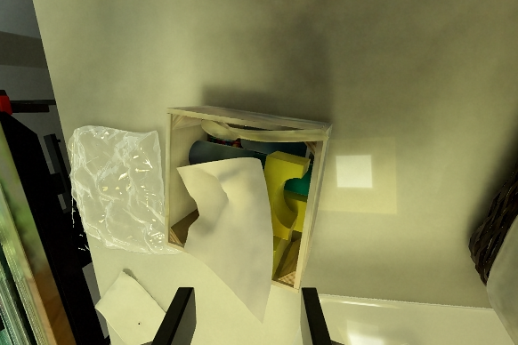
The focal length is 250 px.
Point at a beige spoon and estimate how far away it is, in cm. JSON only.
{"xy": [300, 135], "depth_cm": 16.0}
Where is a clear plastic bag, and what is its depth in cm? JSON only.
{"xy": [129, 217], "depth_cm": 29.6}
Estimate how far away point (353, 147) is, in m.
0.222
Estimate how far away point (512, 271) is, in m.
0.145
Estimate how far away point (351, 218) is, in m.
0.234
